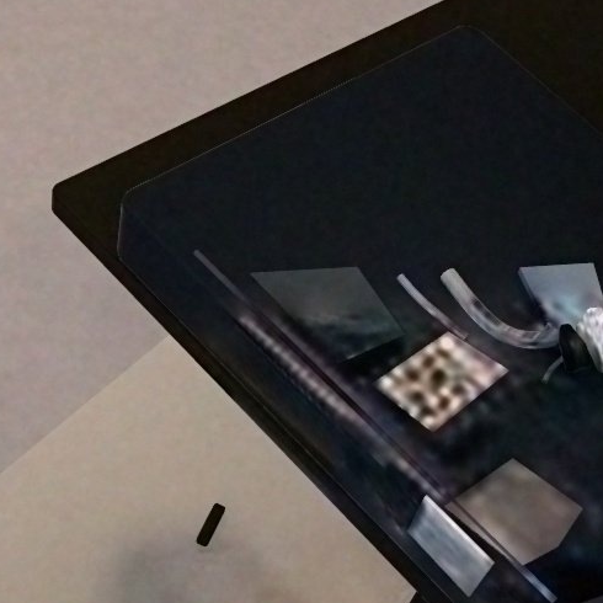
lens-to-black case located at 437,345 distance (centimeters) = 62.1
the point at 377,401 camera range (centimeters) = 59.1
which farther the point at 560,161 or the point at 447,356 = point at 560,161
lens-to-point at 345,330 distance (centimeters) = 61.5
